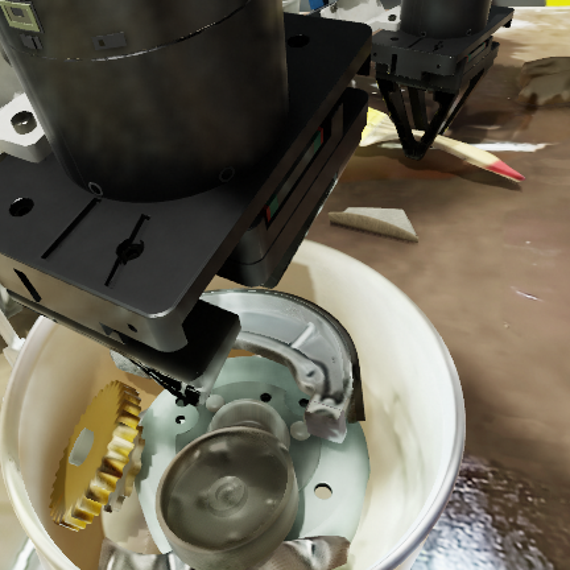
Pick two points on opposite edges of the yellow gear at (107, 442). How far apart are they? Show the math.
True size ~ 6.1 cm
Endpoints: (74, 530), (130, 386)
Apparent size = sqrt((130 - 74)**2 + (530 - 386)**2) = 155 px
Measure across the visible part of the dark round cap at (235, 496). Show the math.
True size ~ 5.2 cm
Endpoints: (163, 532), (294, 467)
Apparent size = sqrt((294 - 163)**2 + (532 - 467)**2) = 146 px
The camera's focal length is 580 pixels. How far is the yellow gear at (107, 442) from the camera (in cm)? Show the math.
Distance from the camera = focal length * true size / apparent size = 580 * 6.1 / 155 = 22.8 cm
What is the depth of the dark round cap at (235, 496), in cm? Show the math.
Distance from the camera = focal length * true size / apparent size = 580 * 5.2 / 146 = 20.7 cm
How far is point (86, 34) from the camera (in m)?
0.09
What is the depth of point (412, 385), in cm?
25.7
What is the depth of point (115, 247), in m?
0.12
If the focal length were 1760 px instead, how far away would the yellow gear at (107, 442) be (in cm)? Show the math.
Distance from the camera = focal length * true size / apparent size = 1760 * 6.1 / 155 = 69.3 cm
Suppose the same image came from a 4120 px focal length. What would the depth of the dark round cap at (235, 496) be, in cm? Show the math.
Distance from the camera = focal length * true size / apparent size = 4120 * 5.2 / 146 = 146.7 cm
